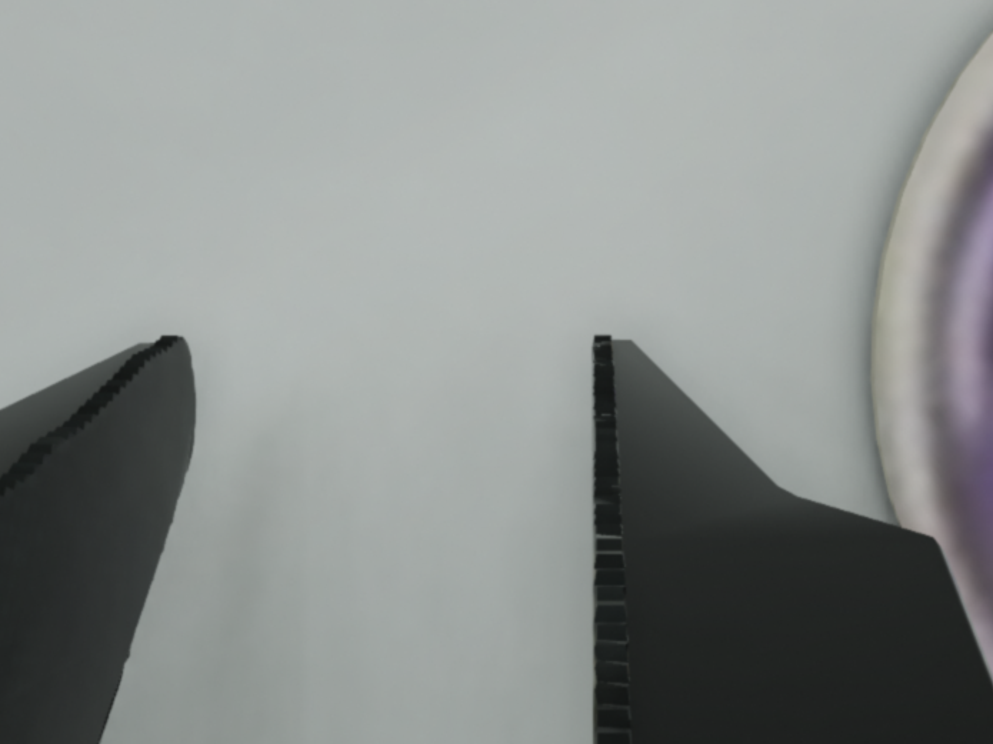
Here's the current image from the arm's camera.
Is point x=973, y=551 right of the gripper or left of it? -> Right!
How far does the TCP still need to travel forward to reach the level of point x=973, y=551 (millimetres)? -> Point x=973, y=551 is 23 millimetres ahead.
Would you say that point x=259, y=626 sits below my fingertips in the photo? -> Yes.
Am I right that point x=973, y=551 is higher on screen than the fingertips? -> No.
